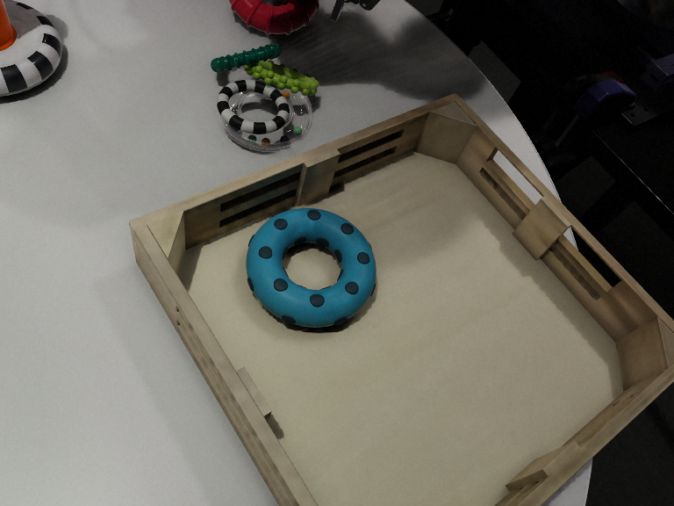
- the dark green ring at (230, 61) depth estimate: 48.7 cm
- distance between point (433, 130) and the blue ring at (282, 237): 17.7 cm
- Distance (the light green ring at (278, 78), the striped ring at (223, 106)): 5.6 cm
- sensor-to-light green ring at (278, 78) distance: 48.7 cm
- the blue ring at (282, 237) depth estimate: 41.8 cm
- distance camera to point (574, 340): 45.4 cm
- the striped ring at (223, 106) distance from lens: 46.5 cm
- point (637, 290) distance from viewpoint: 42.7 cm
